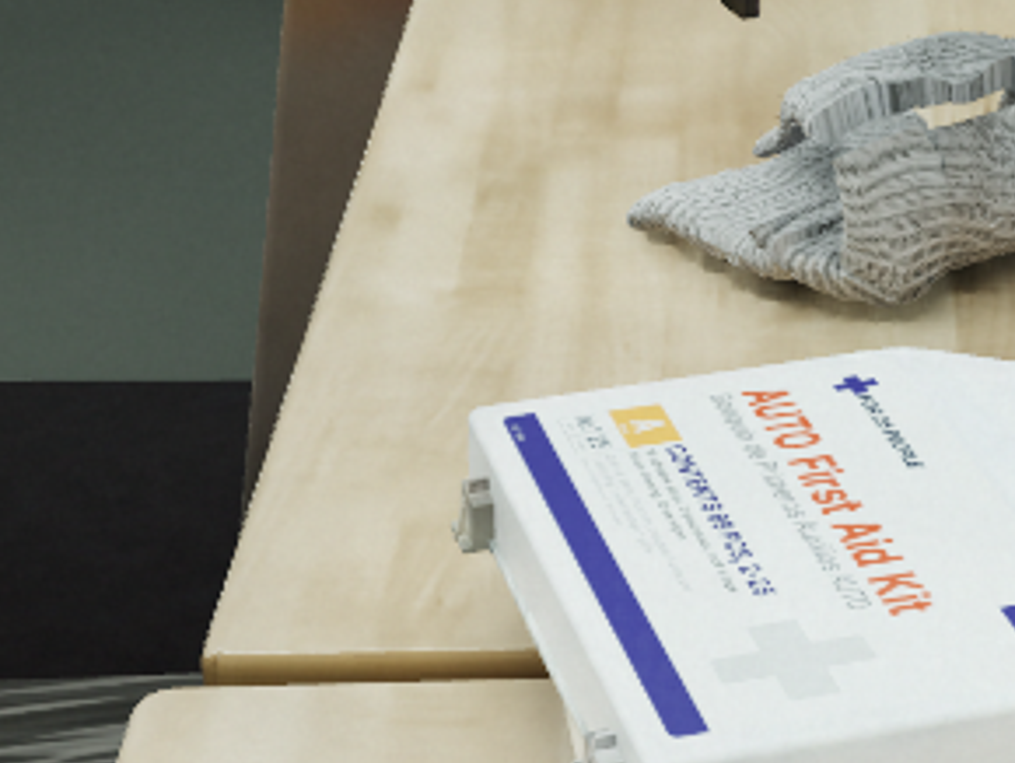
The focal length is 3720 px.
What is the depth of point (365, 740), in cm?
107.6
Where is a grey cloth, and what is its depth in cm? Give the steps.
Location: (936, 190)
Edge pixels: (853, 56), (927, 293)
Apparent size = sqrt((927 - 853)**2 + (293 - 56)**2) = 248 px
Actual size ~ 9.1 cm
Distance = focal length * actual size / apparent size = 3720 * 9.1 / 248 = 136.5 cm
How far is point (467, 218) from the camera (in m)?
1.451
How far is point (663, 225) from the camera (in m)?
1.417
